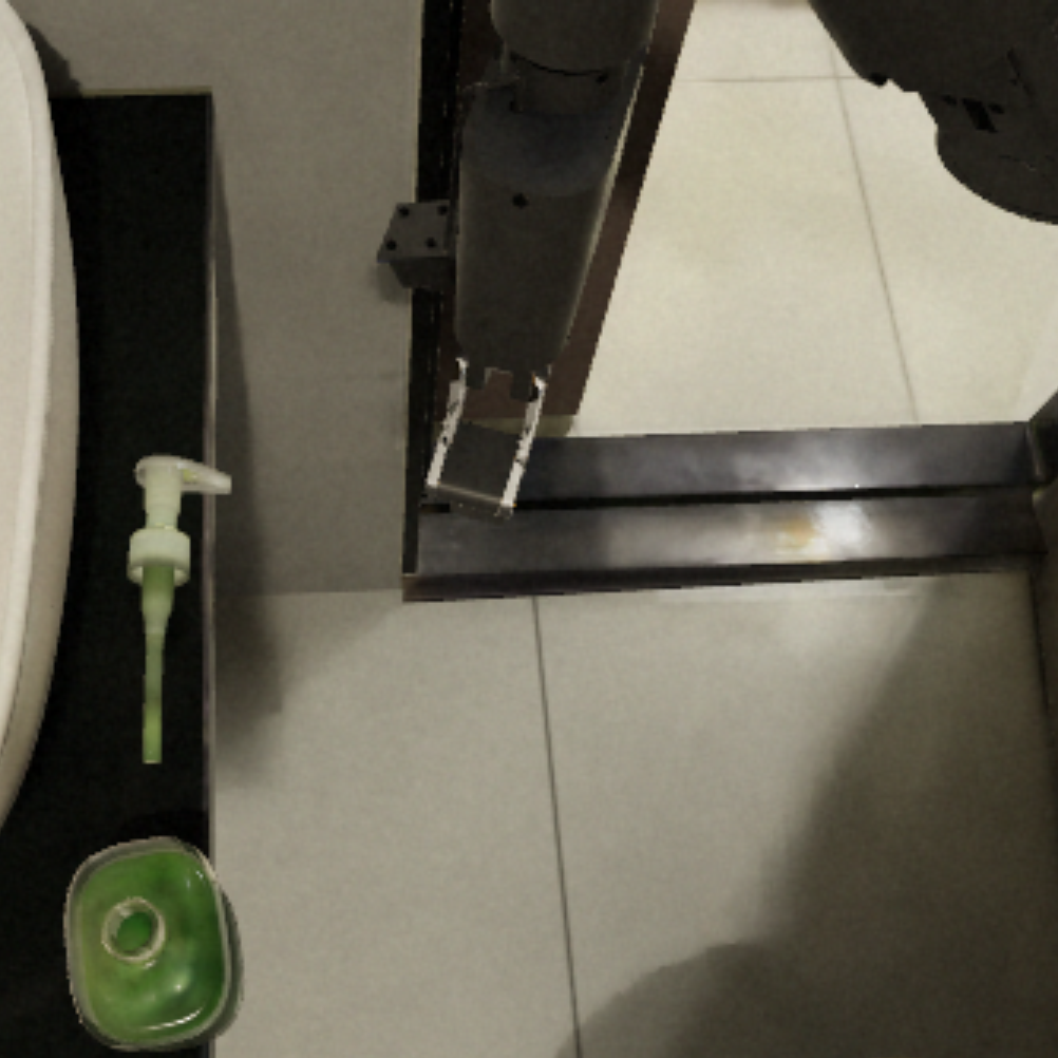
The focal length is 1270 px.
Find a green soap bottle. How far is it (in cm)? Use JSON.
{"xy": [185, 970], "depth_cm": 43.4}
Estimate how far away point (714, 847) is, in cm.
127.8
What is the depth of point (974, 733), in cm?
132.9
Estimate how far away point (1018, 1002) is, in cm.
122.4
